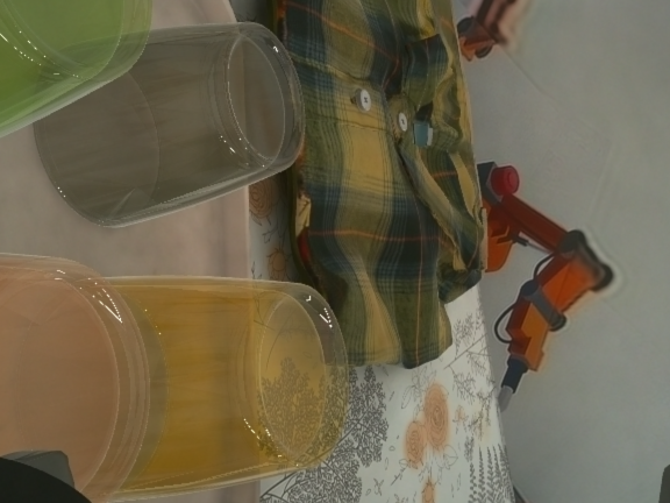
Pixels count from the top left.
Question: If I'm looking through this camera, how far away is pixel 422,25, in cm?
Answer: Maybe 60.5 cm.

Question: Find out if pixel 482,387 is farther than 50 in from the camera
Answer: no

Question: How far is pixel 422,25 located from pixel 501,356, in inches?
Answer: It comes to 13.2 in.

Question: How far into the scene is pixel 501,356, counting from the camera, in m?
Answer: Approximately 0.821 m.

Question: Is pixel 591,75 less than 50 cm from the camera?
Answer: no

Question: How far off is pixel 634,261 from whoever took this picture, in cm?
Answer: That's 75.8 cm.

